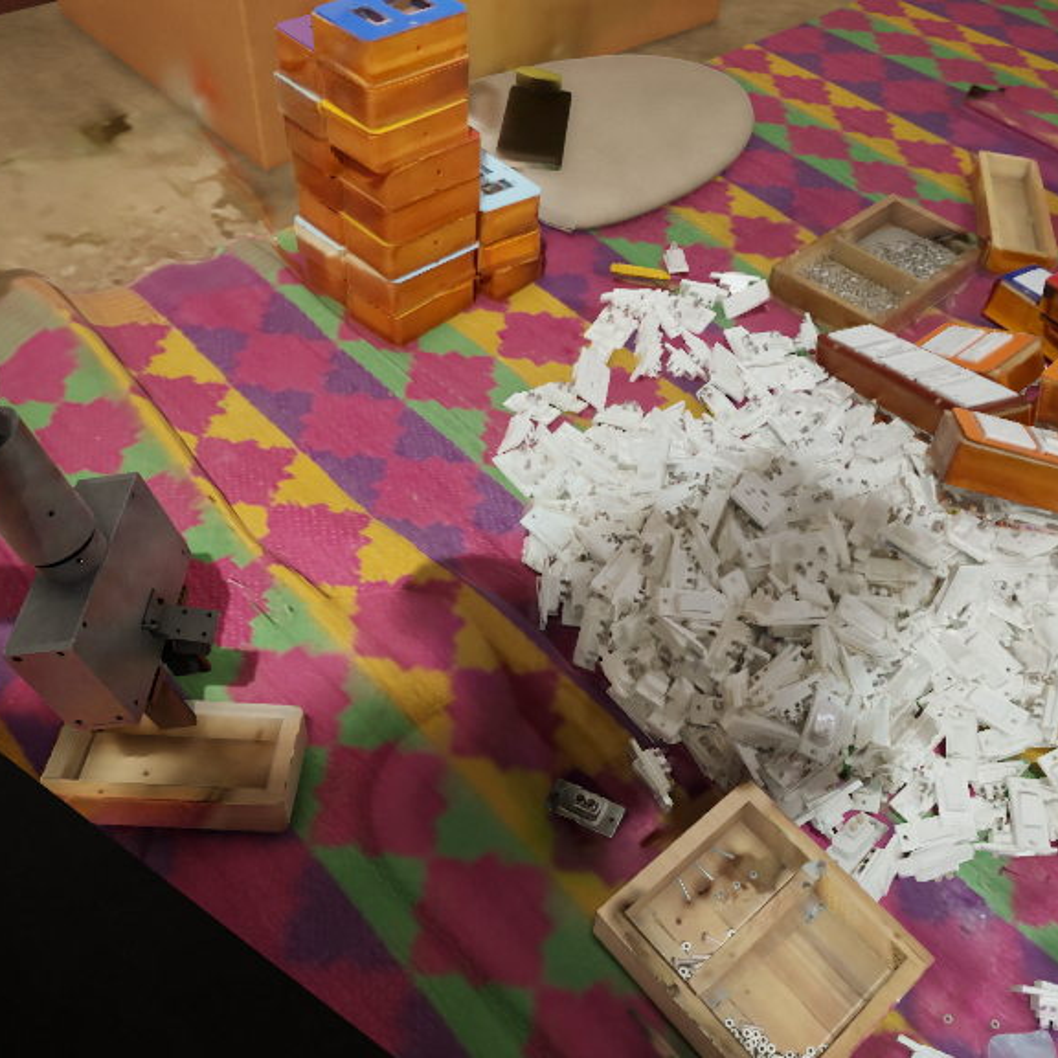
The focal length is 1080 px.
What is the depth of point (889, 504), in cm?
91.0
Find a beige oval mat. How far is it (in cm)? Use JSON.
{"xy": [667, 105], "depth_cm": 146.9}
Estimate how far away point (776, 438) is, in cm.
104.1
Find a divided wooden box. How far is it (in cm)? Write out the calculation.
Position in the image: (730, 987)
Endpoints: (678, 1030), (838, 865)
Size in the image = sqrt((838 - 678)^2 + (1030 - 865)^2) = 230 px
Real size ≈ 14.9 cm
Distance from the camera = focal length * real size / size in the image = 1080 * 14.9 / 230 = 70.0 cm
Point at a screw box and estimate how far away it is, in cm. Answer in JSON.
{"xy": [842, 283], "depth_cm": 126.8}
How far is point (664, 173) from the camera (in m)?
1.356
